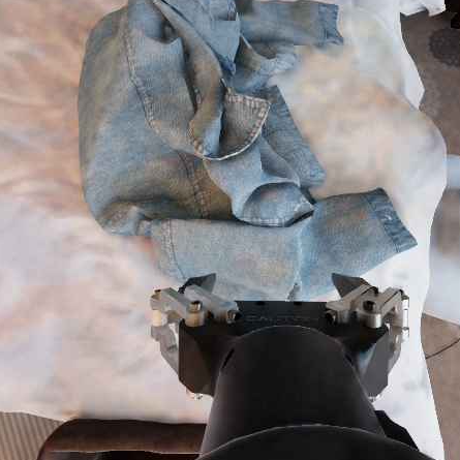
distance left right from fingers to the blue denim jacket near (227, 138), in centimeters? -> 5cm left or so.
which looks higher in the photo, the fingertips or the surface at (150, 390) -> In the photo, the fingertips appear higher than the surface at (150, 390).
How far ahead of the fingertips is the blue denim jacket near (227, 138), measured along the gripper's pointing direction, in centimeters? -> That'd be 6cm.
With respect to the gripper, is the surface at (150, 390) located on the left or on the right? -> Left for the surface at (150, 390).
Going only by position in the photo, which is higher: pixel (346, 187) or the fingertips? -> In the photo, pixel (346, 187) appears higher than the fingertips.
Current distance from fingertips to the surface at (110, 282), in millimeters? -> It measures 294mm.
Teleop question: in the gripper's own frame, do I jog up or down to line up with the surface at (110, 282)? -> Move the gripper down.
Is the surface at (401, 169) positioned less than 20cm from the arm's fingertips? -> nope
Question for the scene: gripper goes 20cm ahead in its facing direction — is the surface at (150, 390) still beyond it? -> nope
